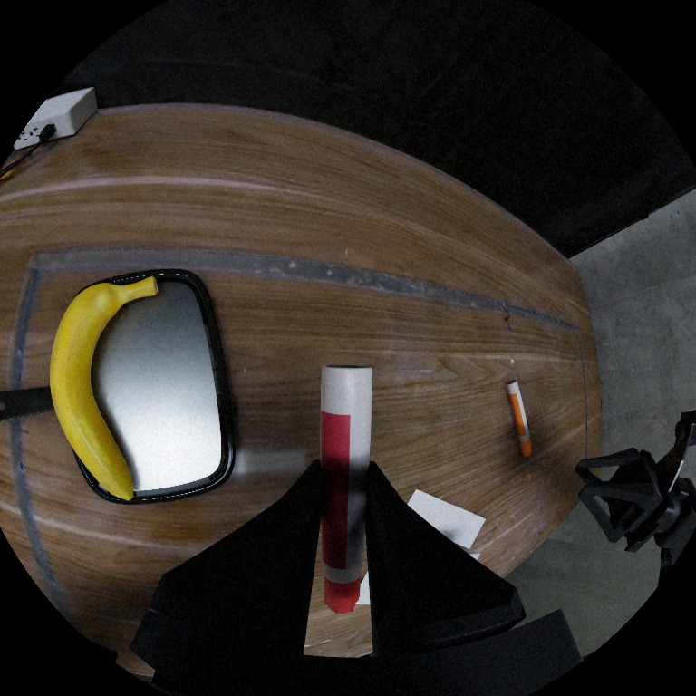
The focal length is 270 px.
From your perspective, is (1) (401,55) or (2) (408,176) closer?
(1) (401,55)

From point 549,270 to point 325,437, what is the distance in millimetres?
717

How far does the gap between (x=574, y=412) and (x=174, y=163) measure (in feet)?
2.778

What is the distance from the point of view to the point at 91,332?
0.431 ft

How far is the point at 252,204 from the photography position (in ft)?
0.773

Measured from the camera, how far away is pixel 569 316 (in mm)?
540

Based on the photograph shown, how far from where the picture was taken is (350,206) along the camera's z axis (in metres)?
0.287

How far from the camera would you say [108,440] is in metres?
0.127

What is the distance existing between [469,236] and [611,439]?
843mm

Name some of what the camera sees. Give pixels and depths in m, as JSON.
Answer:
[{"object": "yellow banana", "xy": [82, 439], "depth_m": 0.109}, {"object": "orange marker", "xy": [519, 418], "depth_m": 0.329}, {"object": "red marker", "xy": [344, 525], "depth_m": 0.085}]

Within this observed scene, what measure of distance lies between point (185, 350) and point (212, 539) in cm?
15.9

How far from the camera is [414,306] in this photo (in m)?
0.295

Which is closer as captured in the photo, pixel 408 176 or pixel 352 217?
pixel 352 217

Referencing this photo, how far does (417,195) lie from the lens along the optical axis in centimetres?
34.6

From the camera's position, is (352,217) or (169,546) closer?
(169,546)

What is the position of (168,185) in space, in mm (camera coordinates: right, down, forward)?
(-186, -168, 199)

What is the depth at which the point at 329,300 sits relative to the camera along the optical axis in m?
0.251

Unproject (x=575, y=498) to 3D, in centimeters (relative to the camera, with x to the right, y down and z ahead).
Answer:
(58.1, 38.6, 43.8)
